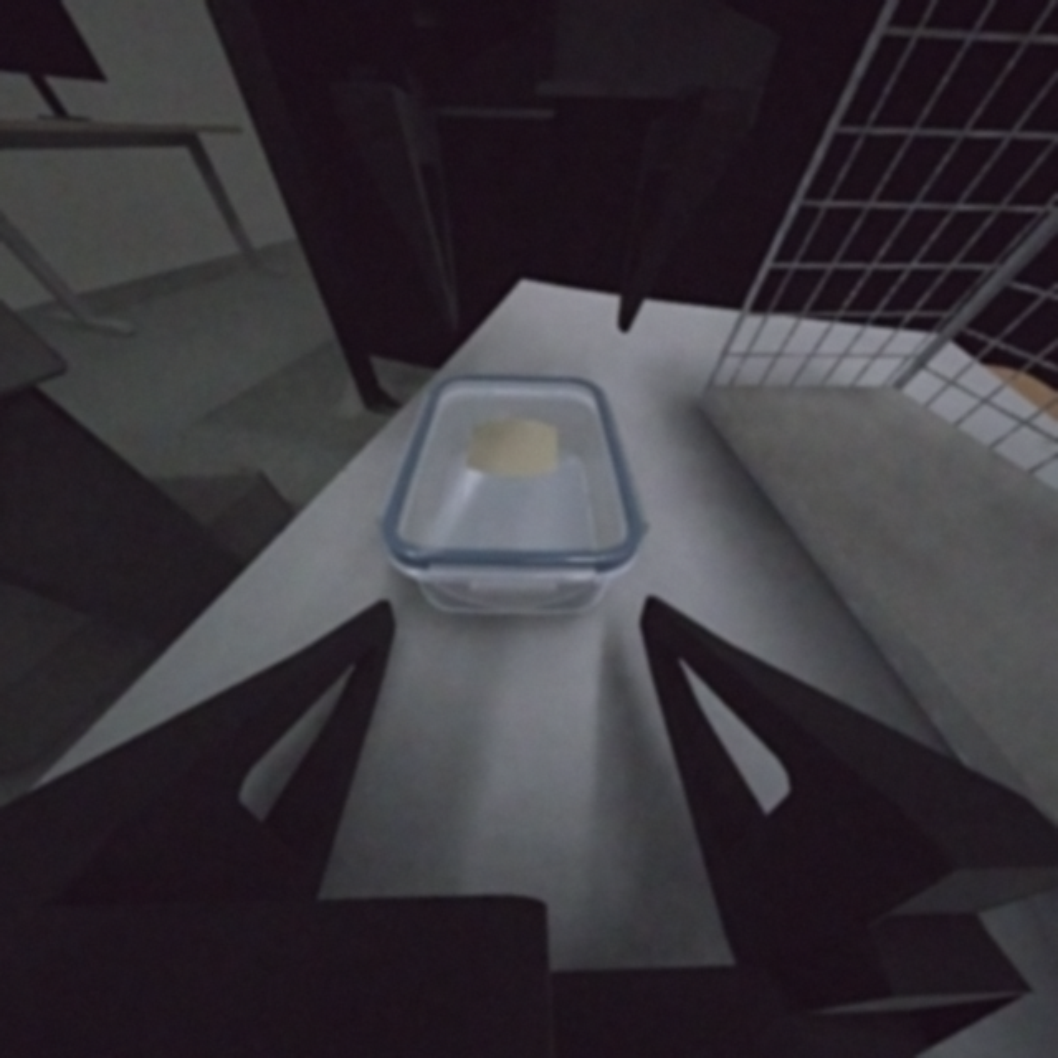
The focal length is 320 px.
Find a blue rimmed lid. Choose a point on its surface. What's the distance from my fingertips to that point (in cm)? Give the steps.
Where the fingertips would meet: at (517, 617), depth ≈ 11.4 cm
Blue rimmed lid: at (468, 519), depth ≈ 10.7 cm
Forward = object depth − fingertip depth = 10.7 − 11.4 = -0.7 cm
Right of the fingertips ≈ -1.6 cm
Down from the fingertips ≈ -3.2 cm
Distance = √(forward² + right² + down²) = √((-0.7)² + (-1.6)² + (-3.2)²) = 3.6 cm
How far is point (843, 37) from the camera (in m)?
0.589
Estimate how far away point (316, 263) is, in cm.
98.9
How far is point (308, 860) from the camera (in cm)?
7.3
